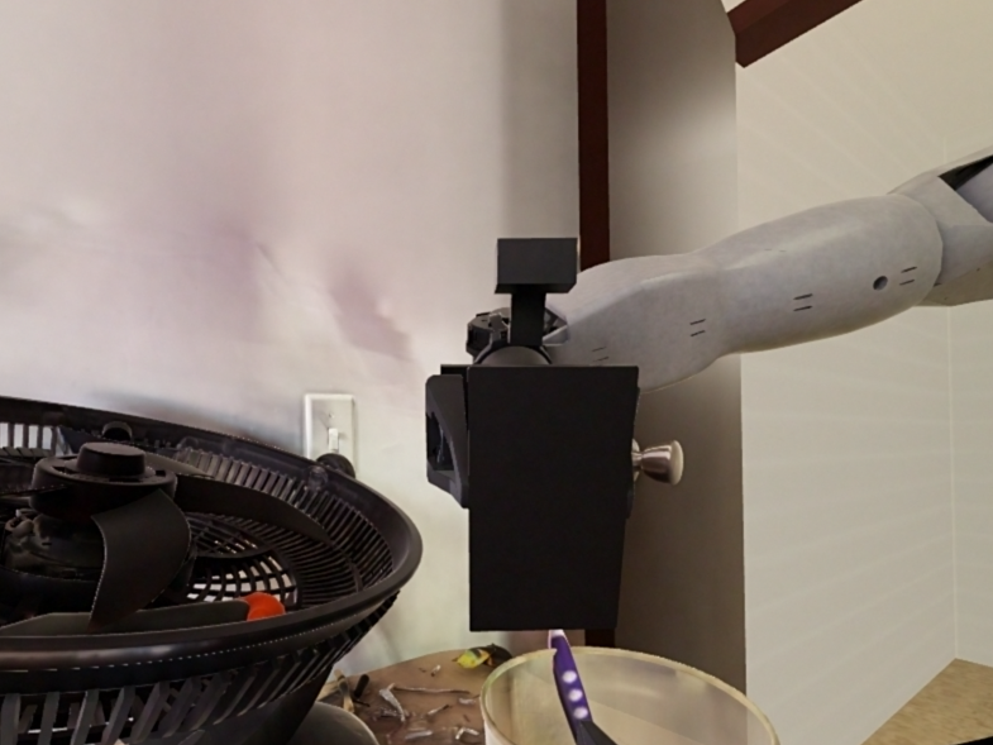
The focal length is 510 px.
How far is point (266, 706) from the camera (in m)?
0.438
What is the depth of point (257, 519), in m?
0.397
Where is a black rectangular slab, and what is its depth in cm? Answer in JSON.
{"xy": [562, 538], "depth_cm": 23.1}
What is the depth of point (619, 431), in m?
0.221
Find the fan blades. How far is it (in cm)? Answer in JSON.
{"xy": [125, 549], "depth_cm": 28.5}
